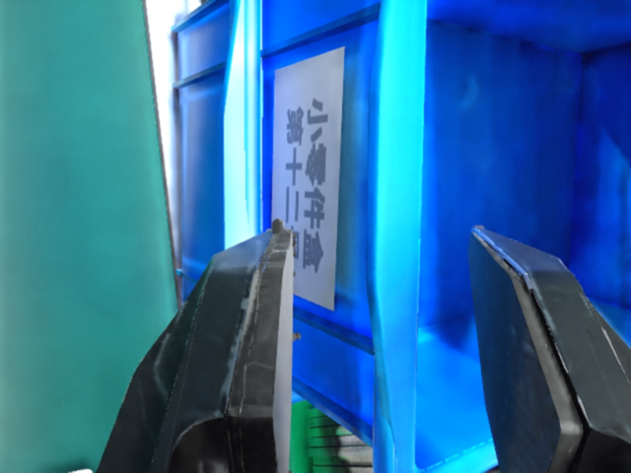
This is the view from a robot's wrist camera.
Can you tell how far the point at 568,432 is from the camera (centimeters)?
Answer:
5.7cm.
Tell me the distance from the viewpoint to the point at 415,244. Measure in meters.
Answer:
I'd estimate 0.107m.
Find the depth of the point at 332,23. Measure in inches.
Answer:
That's 4.7in.
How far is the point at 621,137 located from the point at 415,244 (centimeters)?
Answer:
I'd say 17.8cm.
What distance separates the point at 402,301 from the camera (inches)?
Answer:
Roughly 4.2in from the viewpoint.
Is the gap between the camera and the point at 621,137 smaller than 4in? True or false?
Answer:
False
